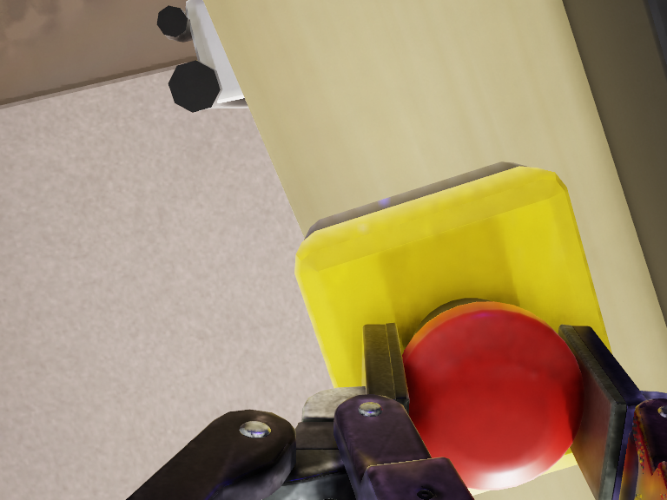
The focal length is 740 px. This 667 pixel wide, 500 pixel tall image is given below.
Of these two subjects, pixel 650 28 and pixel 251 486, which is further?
pixel 650 28

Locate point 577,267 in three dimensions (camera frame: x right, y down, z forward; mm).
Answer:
(57, 4, 172)

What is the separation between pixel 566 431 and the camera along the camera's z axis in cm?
14.4

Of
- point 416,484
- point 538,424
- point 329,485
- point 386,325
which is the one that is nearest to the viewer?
point 416,484

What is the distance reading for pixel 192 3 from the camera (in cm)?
34.8

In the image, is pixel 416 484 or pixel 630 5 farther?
pixel 630 5

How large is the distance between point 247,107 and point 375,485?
1.177 feet

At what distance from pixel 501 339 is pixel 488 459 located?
24 mm

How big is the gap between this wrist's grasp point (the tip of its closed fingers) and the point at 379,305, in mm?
26

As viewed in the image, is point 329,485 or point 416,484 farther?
point 329,485

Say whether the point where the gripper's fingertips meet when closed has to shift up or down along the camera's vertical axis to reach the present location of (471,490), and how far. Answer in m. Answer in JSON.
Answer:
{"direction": "down", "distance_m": 0.032}

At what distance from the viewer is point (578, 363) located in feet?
0.49

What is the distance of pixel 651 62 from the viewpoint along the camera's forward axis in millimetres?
247

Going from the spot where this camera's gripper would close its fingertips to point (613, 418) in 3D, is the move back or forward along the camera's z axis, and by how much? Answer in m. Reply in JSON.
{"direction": "back", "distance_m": 0.039}

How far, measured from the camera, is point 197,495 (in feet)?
0.33

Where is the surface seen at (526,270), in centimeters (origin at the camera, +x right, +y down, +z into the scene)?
(4.5, 0.5, 17.1)

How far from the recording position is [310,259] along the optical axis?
0.571 feet

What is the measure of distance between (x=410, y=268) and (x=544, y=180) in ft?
0.12

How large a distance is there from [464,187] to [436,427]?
0.07 meters

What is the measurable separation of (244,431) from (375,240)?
0.225ft

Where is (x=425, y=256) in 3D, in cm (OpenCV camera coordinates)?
(2.1, 0.2, 17.2)

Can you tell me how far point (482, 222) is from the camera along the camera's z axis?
17.0 centimetres

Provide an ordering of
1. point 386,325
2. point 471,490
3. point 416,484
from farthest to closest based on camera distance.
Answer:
point 471,490
point 386,325
point 416,484

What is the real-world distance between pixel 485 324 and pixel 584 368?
0.90 inches

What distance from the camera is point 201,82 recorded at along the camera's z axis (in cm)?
34.6

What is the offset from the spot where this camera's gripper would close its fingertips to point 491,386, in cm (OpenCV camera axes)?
(-0.2, -0.1, -2.9)

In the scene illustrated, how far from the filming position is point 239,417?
0.12 meters
